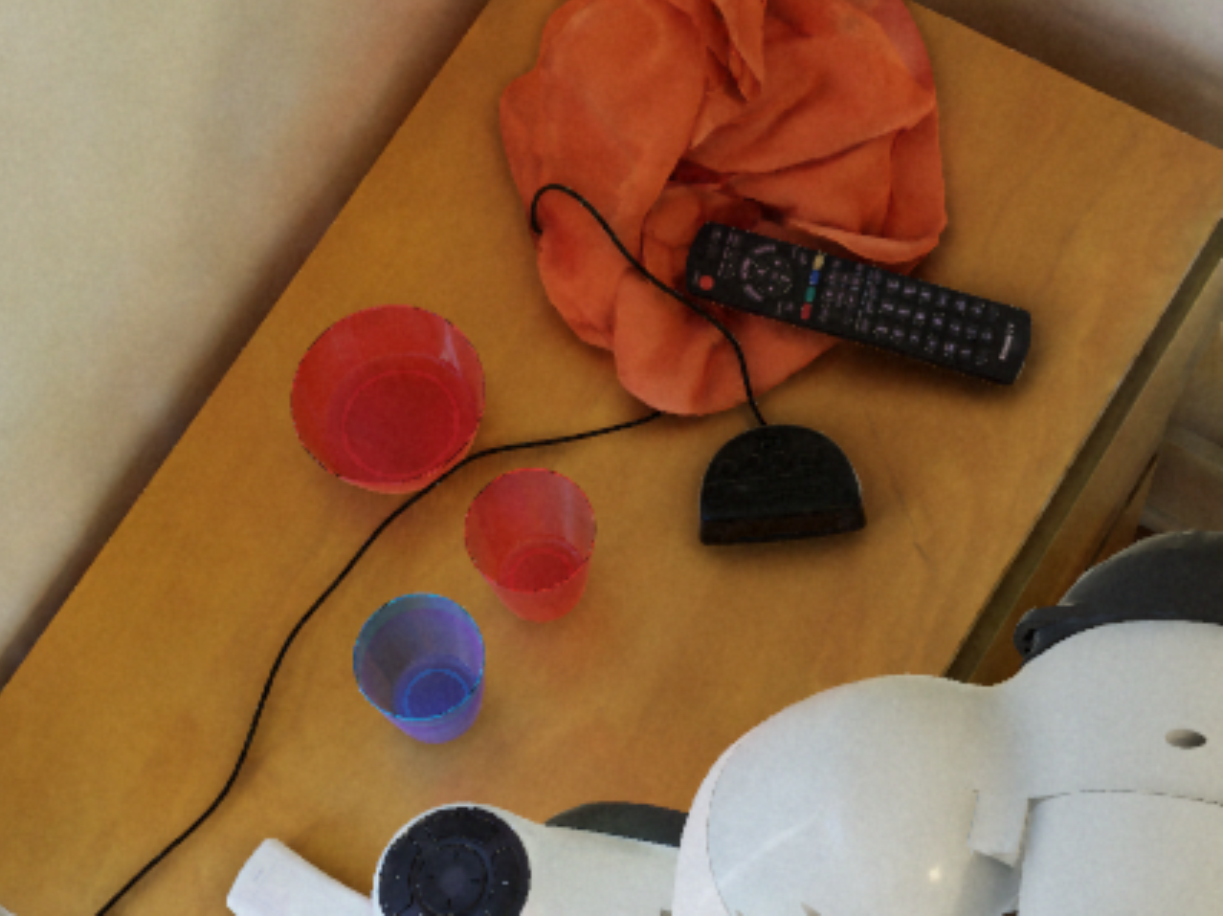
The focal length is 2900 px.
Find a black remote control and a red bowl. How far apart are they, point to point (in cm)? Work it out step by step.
Black remote control: pixel (828, 282), depth ≈ 177.7 cm
Red bowl: pixel (371, 417), depth ≈ 181.6 cm
Difference across the image ≈ 29.3 cm
Depth difference = 181.6 - 177.7 = 3.9 cm
Straight-line distance = sqrt(difference across the image^2 + depth difference^2) = sqrt(29.3^2 + 3.9^2) = 29.6 cm
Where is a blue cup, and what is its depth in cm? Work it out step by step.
Position in the image: (426, 659)
Opposite edges: (419, 594), (419, 740)
Apparent size = 740 - 594 = 146 px
Physical size ≈ 8.6 cm
Distance from the camera = focal length * physical size / apparent size = 2900 * 8.6 / 146 = 170.8 cm
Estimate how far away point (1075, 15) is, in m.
1.929
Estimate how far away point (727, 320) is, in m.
1.795
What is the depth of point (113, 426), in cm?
178.5
